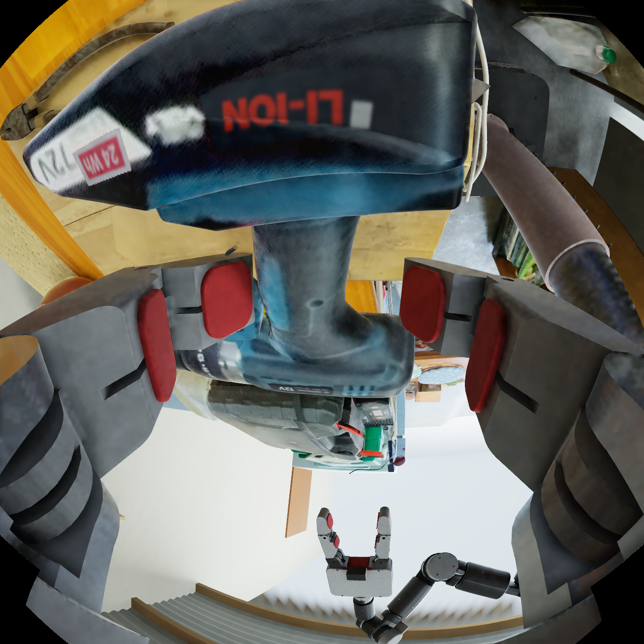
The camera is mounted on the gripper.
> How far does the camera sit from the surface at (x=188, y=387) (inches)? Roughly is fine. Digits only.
20
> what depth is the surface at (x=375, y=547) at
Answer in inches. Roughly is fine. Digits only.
17
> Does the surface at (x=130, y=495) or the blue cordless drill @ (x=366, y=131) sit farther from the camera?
surface at (x=130, y=495)
